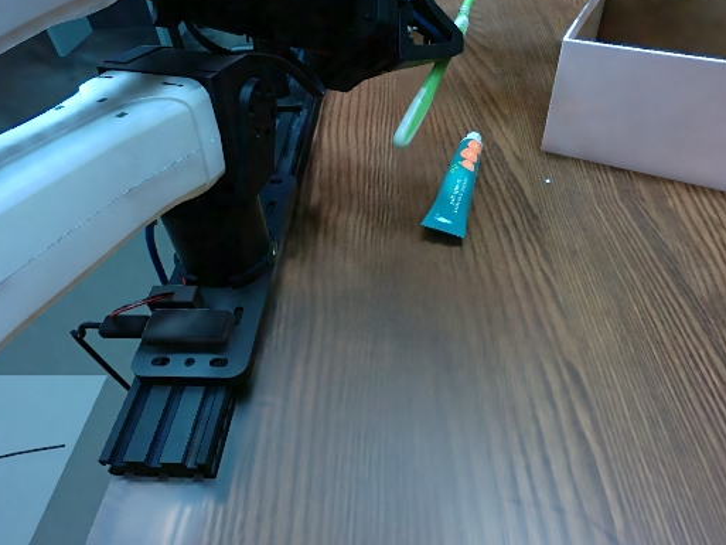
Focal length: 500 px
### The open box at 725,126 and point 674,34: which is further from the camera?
point 674,34

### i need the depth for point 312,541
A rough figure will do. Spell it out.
twenty-five centimetres

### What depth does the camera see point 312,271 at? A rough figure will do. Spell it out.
thirty-eight centimetres

